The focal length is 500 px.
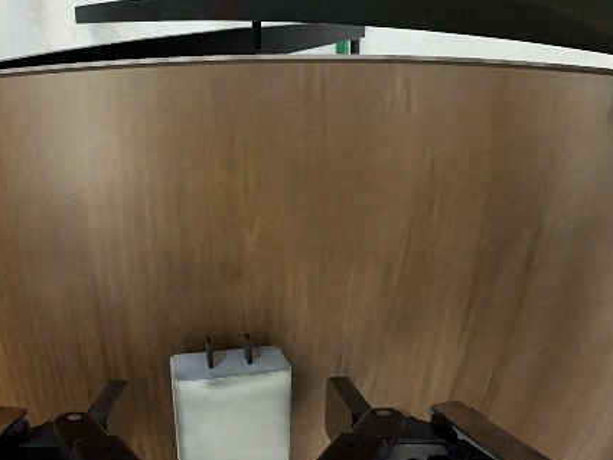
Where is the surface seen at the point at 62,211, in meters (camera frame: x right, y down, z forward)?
(-0.075, -0.005, 0.141)

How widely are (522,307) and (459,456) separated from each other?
0.080 meters

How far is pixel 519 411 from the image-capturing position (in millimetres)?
213

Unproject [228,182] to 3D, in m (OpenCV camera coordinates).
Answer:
(-0.023, -0.014, 0.145)

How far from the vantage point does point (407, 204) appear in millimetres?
157

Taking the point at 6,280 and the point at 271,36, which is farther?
the point at 271,36

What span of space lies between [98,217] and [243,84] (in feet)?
0.198

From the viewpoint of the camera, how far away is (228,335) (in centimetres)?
16.9

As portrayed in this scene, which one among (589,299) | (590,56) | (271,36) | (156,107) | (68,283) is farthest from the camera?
(590,56)

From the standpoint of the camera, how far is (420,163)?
15.2 cm

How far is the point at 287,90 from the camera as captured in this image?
5.36 inches

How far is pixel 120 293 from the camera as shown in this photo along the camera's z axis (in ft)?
0.514

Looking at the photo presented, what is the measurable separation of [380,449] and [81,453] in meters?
0.066

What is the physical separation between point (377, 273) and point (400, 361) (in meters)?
0.042

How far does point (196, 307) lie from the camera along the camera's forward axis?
163 mm

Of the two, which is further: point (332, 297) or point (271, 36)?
point (271, 36)

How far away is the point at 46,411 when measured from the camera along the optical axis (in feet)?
0.580
